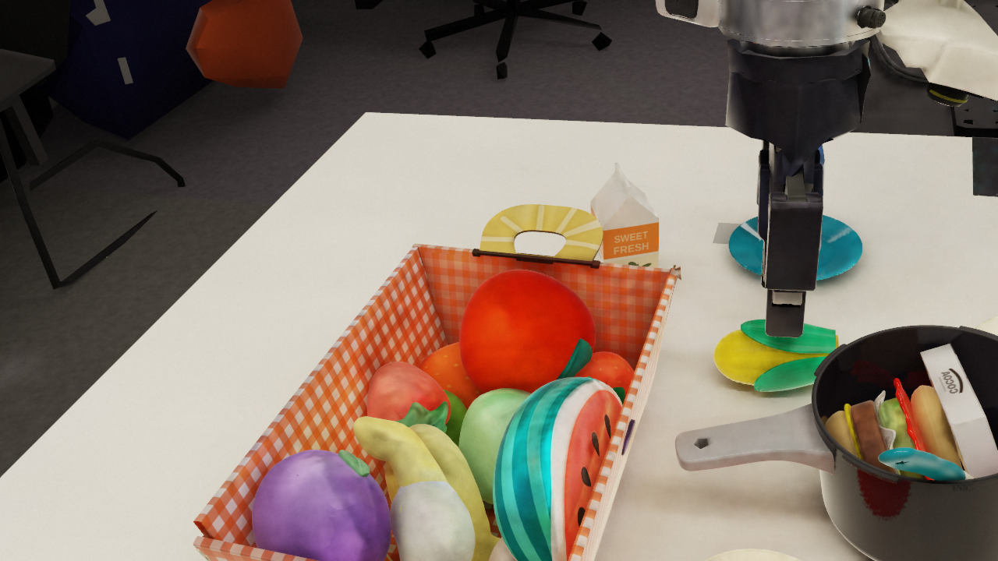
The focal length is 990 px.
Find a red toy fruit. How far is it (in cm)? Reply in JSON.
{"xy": [502, 326], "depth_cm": 56.0}
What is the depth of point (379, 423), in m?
0.512
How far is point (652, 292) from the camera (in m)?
0.598
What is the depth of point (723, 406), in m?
0.629
